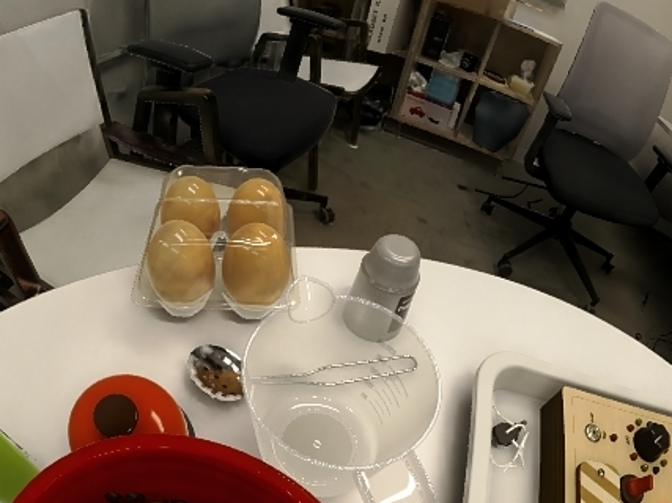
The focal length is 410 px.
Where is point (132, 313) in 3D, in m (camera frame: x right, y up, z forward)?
(-0.139, -0.041, 0.257)

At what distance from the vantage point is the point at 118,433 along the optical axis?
158 mm

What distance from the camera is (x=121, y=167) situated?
946mm

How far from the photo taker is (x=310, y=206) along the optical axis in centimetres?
161.4

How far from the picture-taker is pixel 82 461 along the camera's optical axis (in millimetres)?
135

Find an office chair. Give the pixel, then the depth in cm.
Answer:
(194, 25), 102.0 cm

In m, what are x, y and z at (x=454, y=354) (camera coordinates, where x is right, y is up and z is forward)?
(0.085, -0.074, 0.282)

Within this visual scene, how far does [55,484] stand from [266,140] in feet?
3.156

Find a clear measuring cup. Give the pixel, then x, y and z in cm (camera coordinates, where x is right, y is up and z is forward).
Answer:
[375, 390], at (2.1, -7.6, 21.5)

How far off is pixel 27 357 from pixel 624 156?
200.5 cm

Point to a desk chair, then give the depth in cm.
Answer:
[616, 54], 127.0 cm

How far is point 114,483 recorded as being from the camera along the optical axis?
5.72 inches

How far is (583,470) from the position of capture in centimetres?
18.2

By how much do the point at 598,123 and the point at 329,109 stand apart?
1.149m

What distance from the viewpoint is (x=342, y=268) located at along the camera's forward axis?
0.327 m

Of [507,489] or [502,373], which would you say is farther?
[502,373]

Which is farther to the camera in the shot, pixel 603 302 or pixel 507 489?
pixel 603 302

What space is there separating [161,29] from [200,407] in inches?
40.08

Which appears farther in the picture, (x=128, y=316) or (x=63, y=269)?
(x=63, y=269)

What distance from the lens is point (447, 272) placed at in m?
0.347

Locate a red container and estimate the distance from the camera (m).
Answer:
[54, 495], 0.124 m
